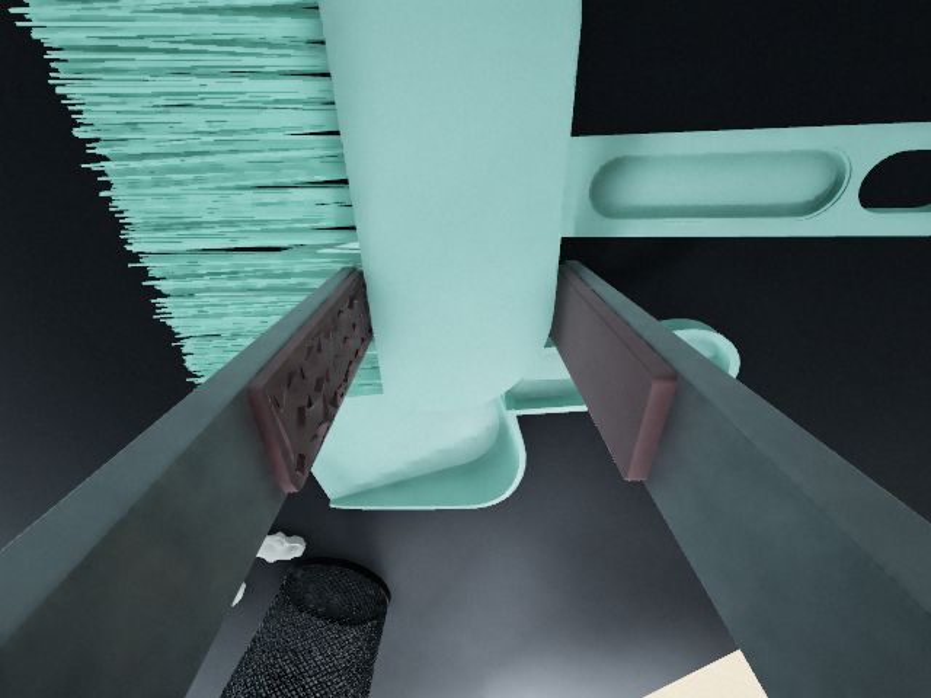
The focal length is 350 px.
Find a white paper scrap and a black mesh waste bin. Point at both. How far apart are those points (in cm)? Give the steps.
White paper scrap: pixel (269, 547), depth ~ 24.3 cm
Black mesh waste bin: pixel (316, 564), depth ~ 25.3 cm
Difference across the image ~ 3.3 cm
Depth difference = 25.3 - 24.3 = 1.0 cm
Straight-line distance = sqrt(difference across the image**2 + depth difference**2) = sqrt(3.3**2 + 1.0**2) = 3.4 cm
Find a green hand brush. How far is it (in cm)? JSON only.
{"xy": [466, 294], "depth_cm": 8.7}
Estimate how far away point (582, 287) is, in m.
0.075
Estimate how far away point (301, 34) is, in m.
0.071
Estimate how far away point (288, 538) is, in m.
0.245
